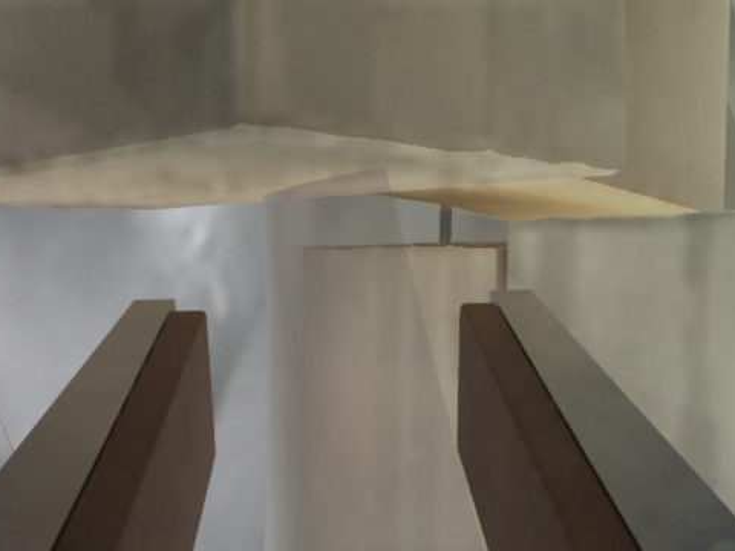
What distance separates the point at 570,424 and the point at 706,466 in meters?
0.065

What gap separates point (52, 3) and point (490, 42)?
0.110 ft

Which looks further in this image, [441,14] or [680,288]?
[680,288]

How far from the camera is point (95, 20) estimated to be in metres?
0.062

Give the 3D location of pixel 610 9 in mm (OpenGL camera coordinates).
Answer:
(23, 25, -84)

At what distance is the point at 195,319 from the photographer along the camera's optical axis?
0.253 ft

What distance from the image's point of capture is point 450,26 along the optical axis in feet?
0.217

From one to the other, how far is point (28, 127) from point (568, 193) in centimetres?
11.6

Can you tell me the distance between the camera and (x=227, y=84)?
53 millimetres

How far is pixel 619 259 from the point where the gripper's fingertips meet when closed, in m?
0.054

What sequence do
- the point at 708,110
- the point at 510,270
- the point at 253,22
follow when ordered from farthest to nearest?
the point at 708,110 > the point at 510,270 > the point at 253,22

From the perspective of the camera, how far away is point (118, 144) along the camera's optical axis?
6.1 centimetres

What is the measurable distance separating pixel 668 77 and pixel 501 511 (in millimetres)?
132

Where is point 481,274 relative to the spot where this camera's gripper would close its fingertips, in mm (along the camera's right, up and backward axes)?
(20, 10, -50)

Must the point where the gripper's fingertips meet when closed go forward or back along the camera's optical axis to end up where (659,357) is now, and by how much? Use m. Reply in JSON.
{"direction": "forward", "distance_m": 0.034}

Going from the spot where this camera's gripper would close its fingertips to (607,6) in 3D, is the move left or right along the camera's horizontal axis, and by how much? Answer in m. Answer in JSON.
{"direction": "right", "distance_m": 0.025}

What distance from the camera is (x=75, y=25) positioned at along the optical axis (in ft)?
0.209

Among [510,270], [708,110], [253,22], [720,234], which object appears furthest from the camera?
[708,110]

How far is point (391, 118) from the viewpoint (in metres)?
0.061

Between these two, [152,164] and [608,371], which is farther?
[608,371]

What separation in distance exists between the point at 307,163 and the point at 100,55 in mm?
18

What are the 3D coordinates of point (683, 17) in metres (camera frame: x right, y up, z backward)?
(0.062, 0.051, -0.178)

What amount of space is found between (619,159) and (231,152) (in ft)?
0.134

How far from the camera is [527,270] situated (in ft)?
0.428

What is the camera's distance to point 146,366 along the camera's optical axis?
0.220 ft

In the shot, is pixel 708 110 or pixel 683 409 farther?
pixel 708 110

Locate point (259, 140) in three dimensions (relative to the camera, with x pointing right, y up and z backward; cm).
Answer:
(-0.7, 0.9, -5.7)
